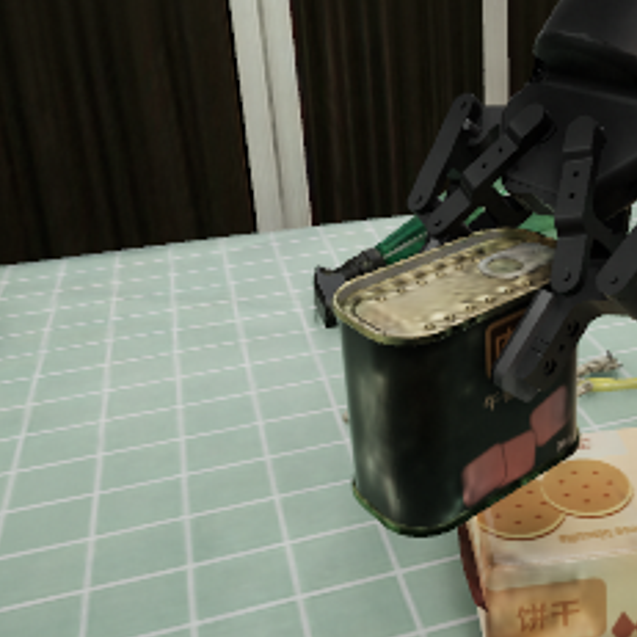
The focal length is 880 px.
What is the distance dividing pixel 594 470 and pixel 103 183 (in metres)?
0.846

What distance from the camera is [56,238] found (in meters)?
1.180

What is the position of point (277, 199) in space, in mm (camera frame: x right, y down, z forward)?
(-47, -141, 1040)

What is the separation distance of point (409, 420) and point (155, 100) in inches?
32.41

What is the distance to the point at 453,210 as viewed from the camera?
35.4 cm

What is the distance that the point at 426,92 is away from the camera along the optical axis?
1221 mm

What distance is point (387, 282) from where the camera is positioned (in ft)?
1.106

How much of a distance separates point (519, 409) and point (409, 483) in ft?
0.165

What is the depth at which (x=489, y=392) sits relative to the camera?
318 mm

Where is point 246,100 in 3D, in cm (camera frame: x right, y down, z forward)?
(-8.0, -24.9, 99.8)

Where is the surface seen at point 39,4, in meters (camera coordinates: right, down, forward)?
(-0.324, -0.371, 1.050)

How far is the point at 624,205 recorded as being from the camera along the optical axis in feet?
1.037

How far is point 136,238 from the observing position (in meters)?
1.133

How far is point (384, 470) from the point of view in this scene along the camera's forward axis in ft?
1.069

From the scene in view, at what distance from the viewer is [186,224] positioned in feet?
3.610

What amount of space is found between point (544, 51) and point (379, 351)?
0.138m
